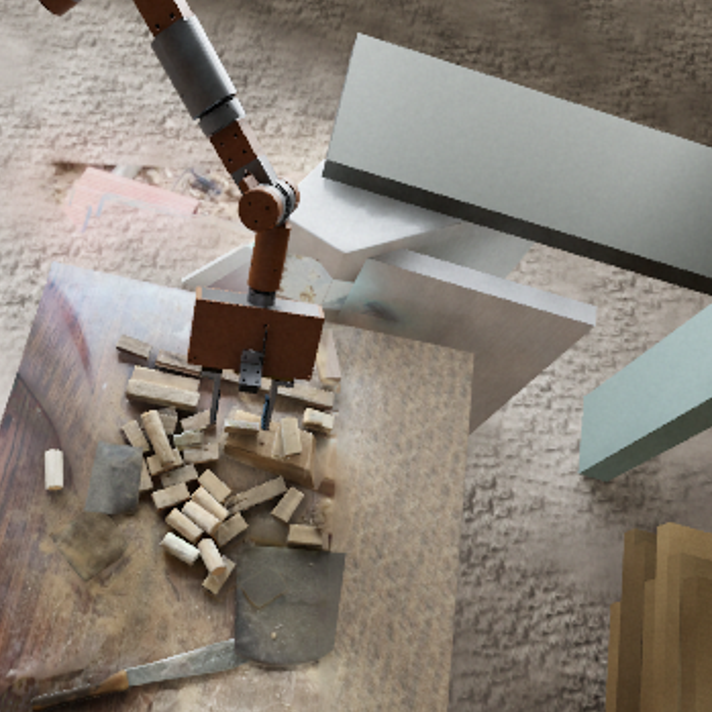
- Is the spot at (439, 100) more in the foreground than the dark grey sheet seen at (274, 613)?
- no
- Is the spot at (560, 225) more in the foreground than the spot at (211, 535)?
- no
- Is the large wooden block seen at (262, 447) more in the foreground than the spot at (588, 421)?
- yes
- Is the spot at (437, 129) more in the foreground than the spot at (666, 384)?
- yes
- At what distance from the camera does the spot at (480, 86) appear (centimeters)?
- Around 134 cm.
